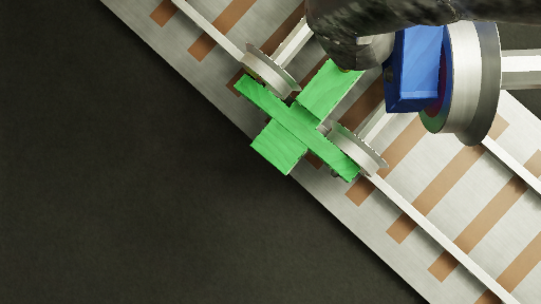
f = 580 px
The estimated depth of the wheelset near [277, 77] from the camera is eleven inches.
As the crow flies, the wheelset near [277, 77] to point [524, 135] is five inches.
Point [410, 265] sits twelve inches from the camera.
Point [0, 209] sits thirteen inches from the camera.
